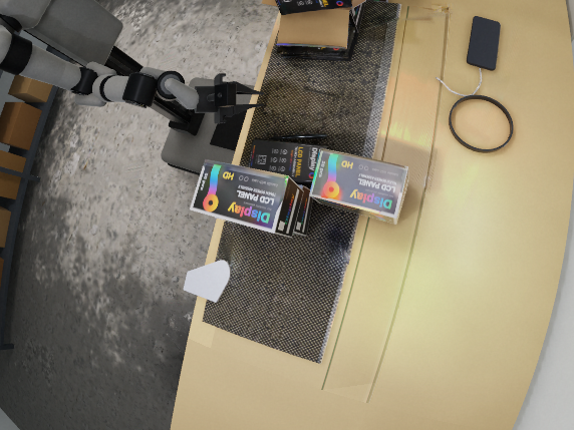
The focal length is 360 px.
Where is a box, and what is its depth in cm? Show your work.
Position in the image: (257, 199)
Endpoints: (197, 181), (298, 209)
Span in the image = √((298 - 197)² + (209 - 181)²) = 105 px
Real span ≈ 20.1 cm
Distance from the camera = focal length · real span / span in the image = 360 · 20.1 / 105 = 68.9 cm
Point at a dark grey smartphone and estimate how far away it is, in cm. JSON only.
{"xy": [485, 43], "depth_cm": 72.8}
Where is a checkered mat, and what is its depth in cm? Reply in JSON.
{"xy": [257, 297], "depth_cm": 81.4}
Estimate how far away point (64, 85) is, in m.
0.730
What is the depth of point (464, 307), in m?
0.677
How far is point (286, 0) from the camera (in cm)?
73.7
